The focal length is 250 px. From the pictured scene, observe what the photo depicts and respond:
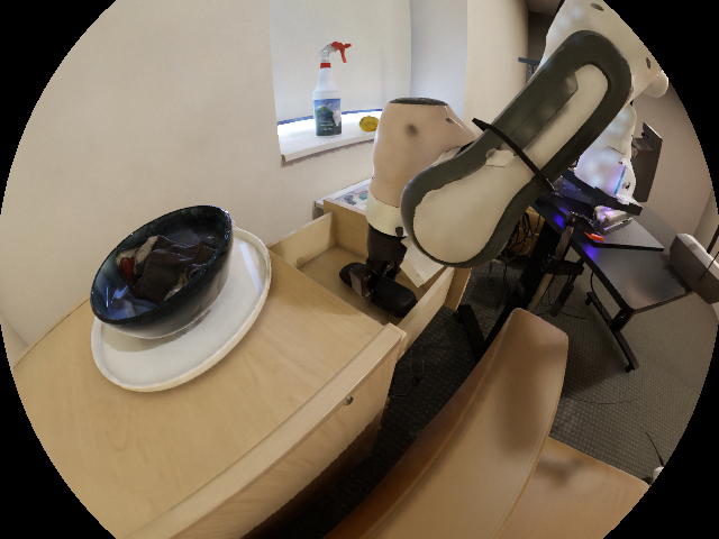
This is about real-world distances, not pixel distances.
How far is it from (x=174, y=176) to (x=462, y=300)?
1294 millimetres

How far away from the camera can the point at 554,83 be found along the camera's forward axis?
92mm

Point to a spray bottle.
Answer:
[331,118]

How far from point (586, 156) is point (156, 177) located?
3.035 feet

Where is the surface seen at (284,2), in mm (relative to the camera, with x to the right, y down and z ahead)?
(-293, -1048, 545)

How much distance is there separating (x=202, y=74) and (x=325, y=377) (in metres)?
0.565

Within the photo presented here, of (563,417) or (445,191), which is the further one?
(563,417)

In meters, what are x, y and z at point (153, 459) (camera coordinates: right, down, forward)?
(-0.163, 0.150, 0.107)

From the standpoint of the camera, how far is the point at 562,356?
214 mm

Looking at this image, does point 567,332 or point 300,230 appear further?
point 567,332

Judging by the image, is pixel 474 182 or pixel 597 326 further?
pixel 597 326

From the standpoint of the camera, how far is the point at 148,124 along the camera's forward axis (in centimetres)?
29.0

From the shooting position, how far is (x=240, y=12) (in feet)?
0.923

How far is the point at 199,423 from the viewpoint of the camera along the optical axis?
5.58 inches

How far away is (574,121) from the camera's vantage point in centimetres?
9.9

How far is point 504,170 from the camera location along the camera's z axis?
143 mm

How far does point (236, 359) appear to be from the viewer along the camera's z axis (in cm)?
19.1

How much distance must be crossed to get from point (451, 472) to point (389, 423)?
0.741 meters
